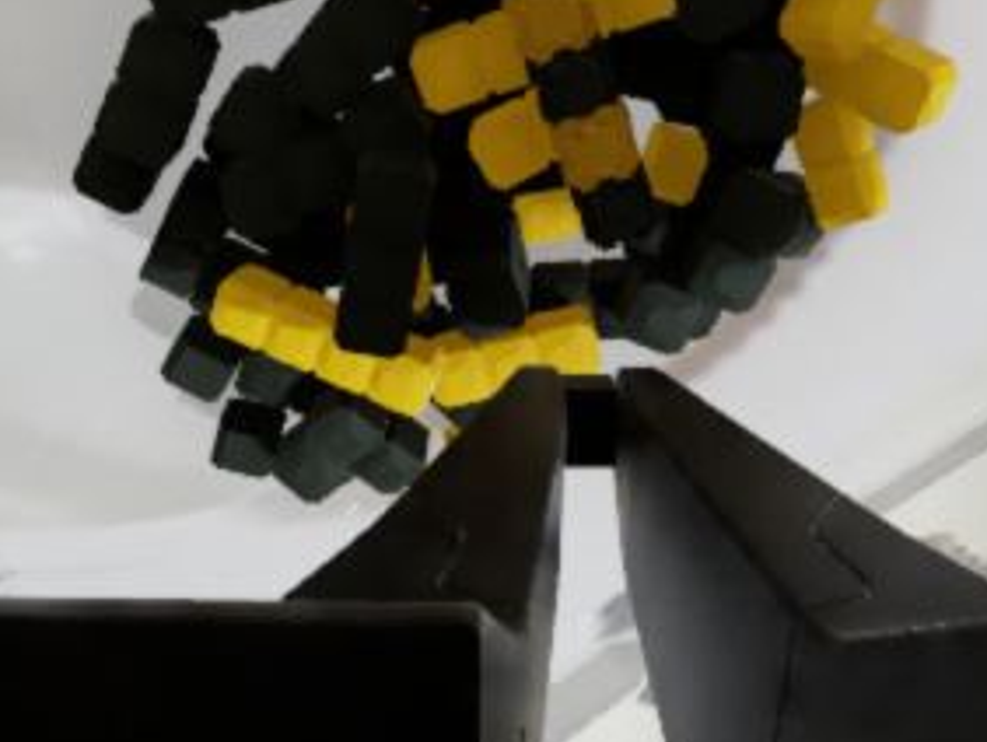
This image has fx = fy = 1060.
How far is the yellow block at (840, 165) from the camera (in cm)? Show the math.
True span: about 1.4 cm
Edges: (819, 98), (857, 220)
Apparent span = sqrt((857 - 819)^2 + (220 - 98)^2) = 128 px
Depth = focal length * true span / apparent span = 1060 * 1.4 / 128 = 11.6 cm
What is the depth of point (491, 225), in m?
0.127
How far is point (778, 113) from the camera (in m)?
0.113
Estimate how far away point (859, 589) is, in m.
0.064
